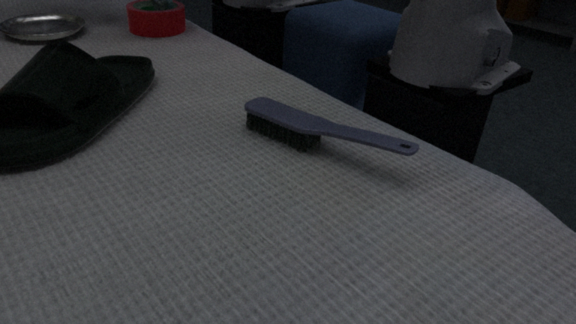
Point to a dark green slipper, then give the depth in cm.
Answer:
[46, 127], 48.9 cm

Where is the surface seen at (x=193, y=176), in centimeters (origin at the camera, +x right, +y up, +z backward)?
(-9.4, -1.5, -46.0)

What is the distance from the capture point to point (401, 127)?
70.8 cm

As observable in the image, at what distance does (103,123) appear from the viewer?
20.41 inches

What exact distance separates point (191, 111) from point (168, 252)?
0.26 metres

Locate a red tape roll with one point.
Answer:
[147, 22]

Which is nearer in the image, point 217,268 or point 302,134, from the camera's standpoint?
point 217,268

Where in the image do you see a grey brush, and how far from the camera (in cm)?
(258, 109), 52.6 cm

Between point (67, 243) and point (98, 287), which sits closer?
point (98, 287)

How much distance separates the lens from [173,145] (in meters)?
0.51

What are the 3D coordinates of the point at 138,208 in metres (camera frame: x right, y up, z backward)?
(-0.134, -0.042, -0.413)

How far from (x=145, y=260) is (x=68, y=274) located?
0.180ft

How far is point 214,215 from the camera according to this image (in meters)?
0.41

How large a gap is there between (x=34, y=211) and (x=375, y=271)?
295mm

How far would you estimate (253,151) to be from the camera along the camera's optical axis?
0.51 metres

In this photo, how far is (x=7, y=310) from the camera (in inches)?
12.27

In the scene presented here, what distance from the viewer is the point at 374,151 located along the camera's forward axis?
1.694 feet

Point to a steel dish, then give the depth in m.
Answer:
(34, 23), 0.843 m

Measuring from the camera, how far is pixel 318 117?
515 millimetres

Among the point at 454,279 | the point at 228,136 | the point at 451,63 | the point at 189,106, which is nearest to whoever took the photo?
the point at 454,279

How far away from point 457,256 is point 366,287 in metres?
0.09
